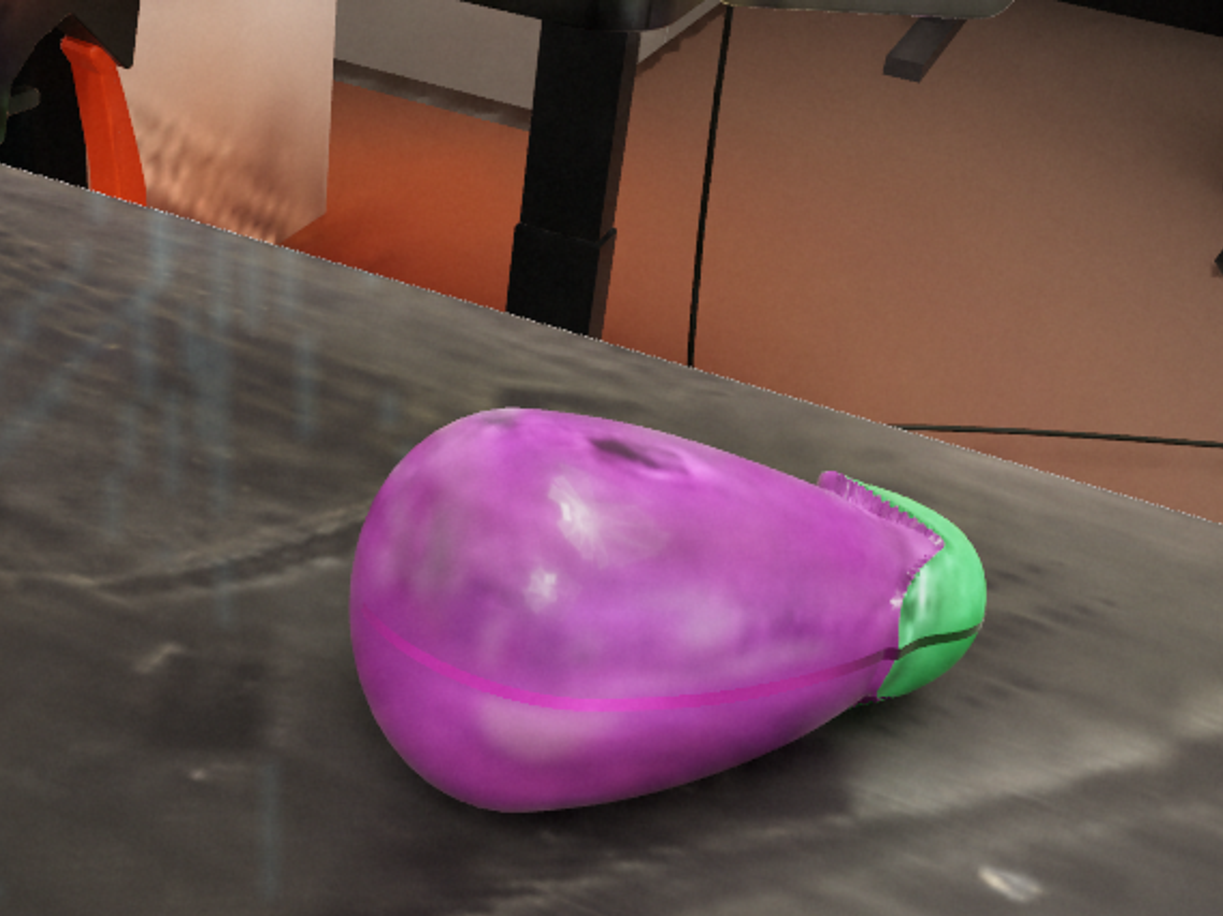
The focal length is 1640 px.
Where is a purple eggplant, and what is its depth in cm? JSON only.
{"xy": [620, 671], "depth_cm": 15.1}
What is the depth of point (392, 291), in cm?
27.6
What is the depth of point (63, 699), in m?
0.181
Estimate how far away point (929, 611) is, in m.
0.181
